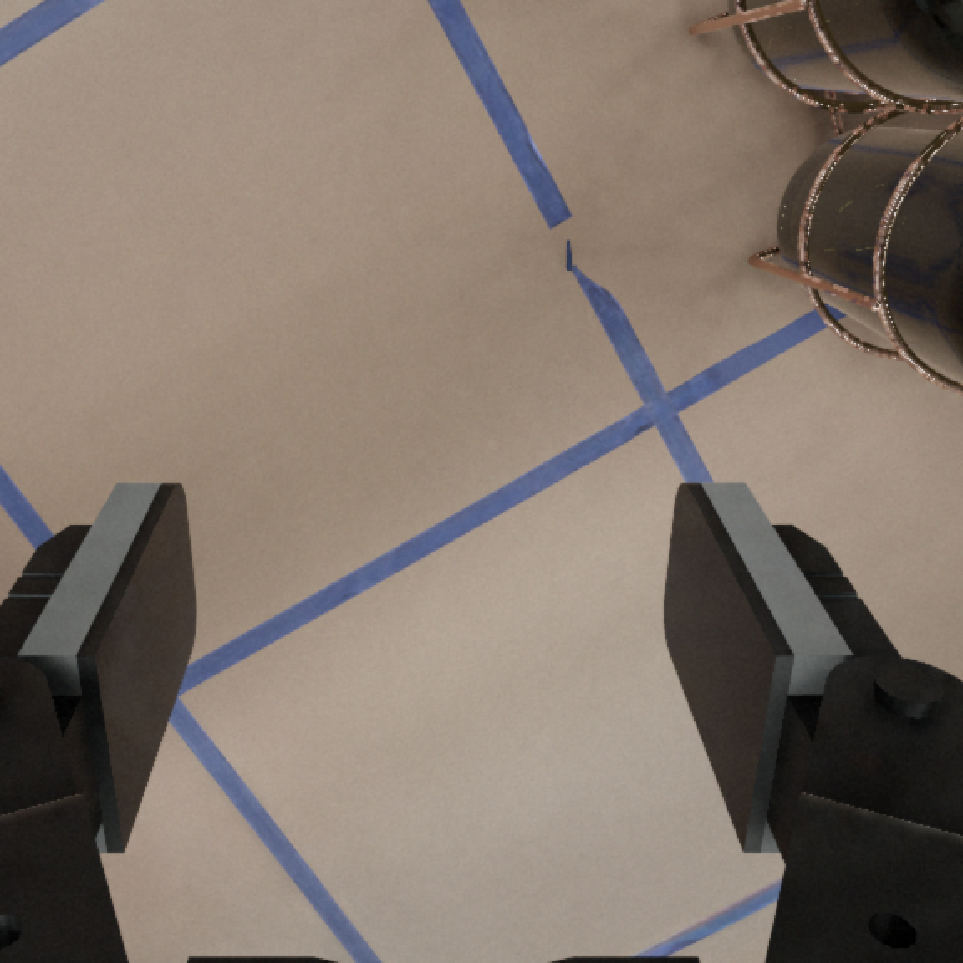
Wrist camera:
**Tell me how to nudge the arm so it's aiming right at the surface at (211, 942). Roughly is fine.**
You'd go 10 cm to the left and 35 cm down.

**How far to the left or right of where the gripper is pointing is the copper wire wine basket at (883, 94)? Roughly is fine.**
About 13 cm to the right.

**distance camera the surface at (733, 69)
Roughly is fine.**
Estimated at 42 cm.

**fingertips—the surface at (119, 249) distance? Roughly is fine.**
The fingertips are 32 cm from the surface at (119, 249).

**so is the surface at (733, 69) left of the tool tip or what
Answer yes or no.**
No

